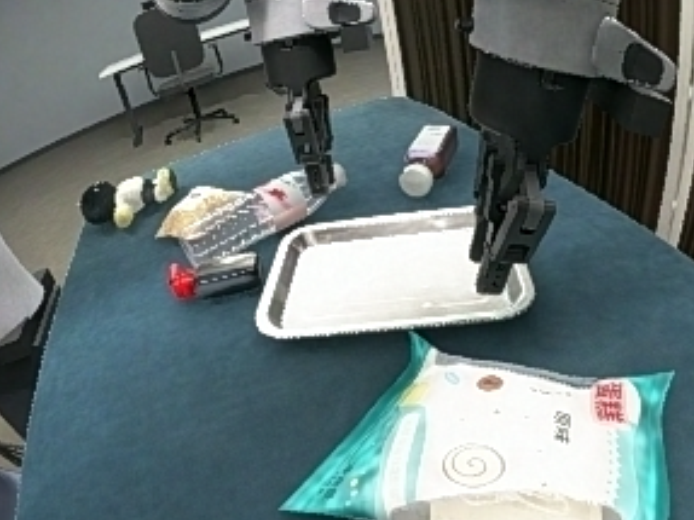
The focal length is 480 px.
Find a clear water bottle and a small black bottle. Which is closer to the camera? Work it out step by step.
Clear water bottle: at (279, 194), depth ≈ 57.3 cm
Small black bottle: at (221, 281), depth ≈ 49.3 cm
Depths: 49.3 < 57.3
Closer to the camera: small black bottle
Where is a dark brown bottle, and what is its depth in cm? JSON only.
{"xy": [443, 139], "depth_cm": 64.9}
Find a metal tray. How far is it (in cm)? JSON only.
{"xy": [363, 267], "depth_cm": 51.3}
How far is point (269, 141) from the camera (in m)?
0.90
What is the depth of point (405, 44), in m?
1.24
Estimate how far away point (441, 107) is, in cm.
130.9
